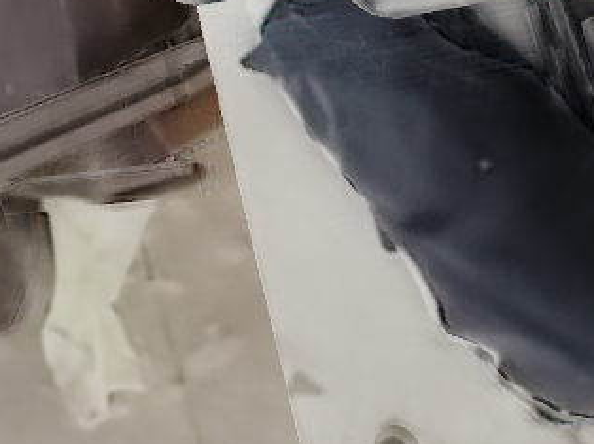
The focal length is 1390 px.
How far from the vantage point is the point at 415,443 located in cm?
67.3

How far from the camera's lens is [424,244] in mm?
589

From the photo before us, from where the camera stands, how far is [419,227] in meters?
0.59

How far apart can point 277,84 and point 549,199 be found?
154 millimetres

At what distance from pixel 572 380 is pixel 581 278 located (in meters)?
0.05

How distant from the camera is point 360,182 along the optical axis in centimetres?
60.5

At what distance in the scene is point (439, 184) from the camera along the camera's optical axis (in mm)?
564

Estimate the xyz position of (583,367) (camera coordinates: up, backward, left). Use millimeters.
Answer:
(-58, -567, -114)

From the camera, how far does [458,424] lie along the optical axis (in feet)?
2.17

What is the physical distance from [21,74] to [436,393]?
2.797 feet

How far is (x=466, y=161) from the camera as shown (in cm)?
55.5

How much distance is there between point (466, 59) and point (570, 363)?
0.13 metres

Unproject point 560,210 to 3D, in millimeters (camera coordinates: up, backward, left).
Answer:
(5, -543, -101)

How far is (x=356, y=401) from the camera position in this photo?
68.6 cm

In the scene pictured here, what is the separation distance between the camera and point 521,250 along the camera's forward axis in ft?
1.80

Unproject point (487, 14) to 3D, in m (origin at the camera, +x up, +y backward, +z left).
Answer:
(0.088, -0.588, -0.080)
